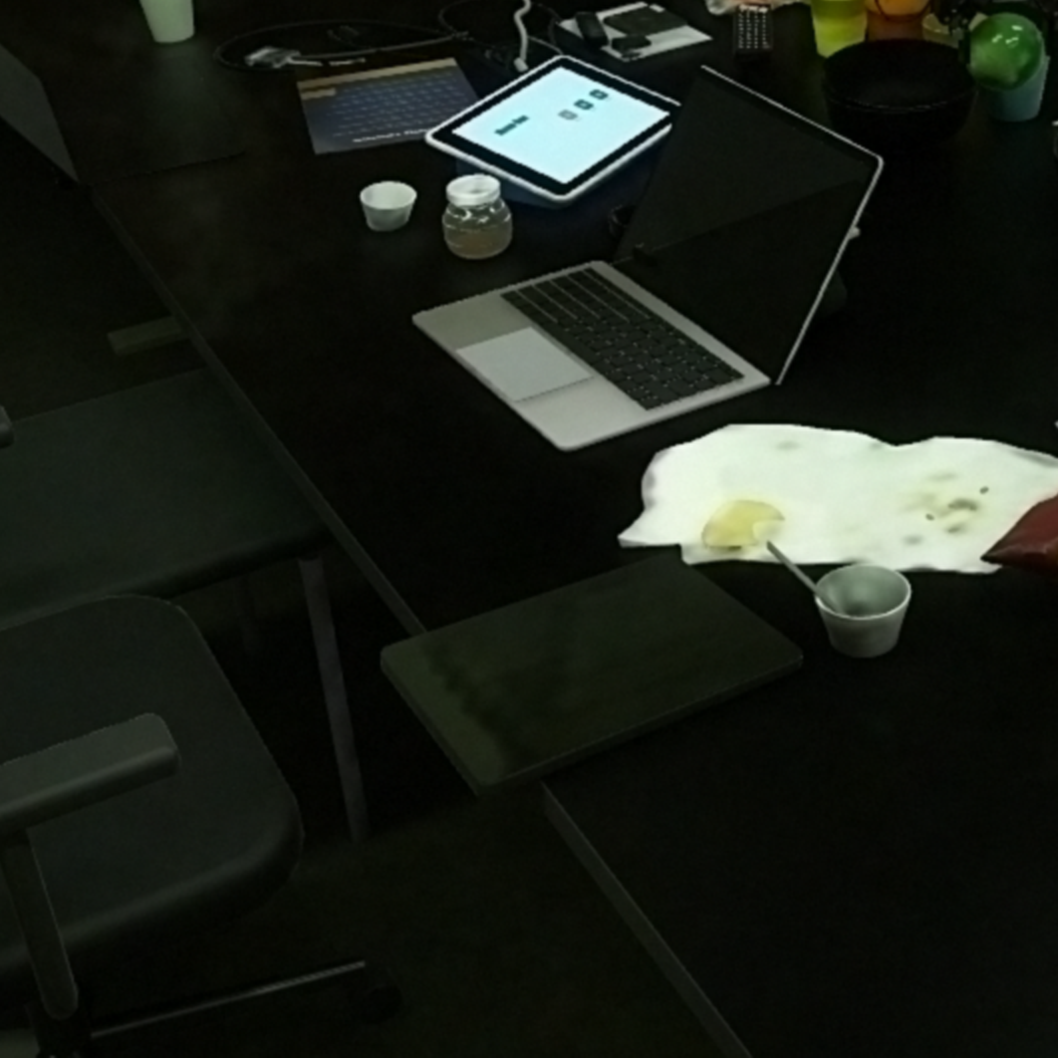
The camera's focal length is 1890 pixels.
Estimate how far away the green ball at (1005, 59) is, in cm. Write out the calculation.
True size ≈ 7.7 cm
Edges: (1001, 91), (1011, 14)
Size in the image = √((1011 − 1001)² + (91 − 14)²) = 78 px
Depth = focal length × true size ÷ size in the image = 1890 × 7.7 ÷ 78 = 186.6 cm
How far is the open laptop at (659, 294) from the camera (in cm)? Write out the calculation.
True size ≈ 36.9 cm
Edges: (521, 416), (840, 137)
Size in the image = √((840 − 521)² + (416 − 137)²) = 424 px
Depth = focal length × true size ÷ size in the image = 1890 × 36.9 ÷ 424 = 164.5 cm
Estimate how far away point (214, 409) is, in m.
2.260
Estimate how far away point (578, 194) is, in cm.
199.7
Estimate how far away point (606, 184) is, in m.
2.062
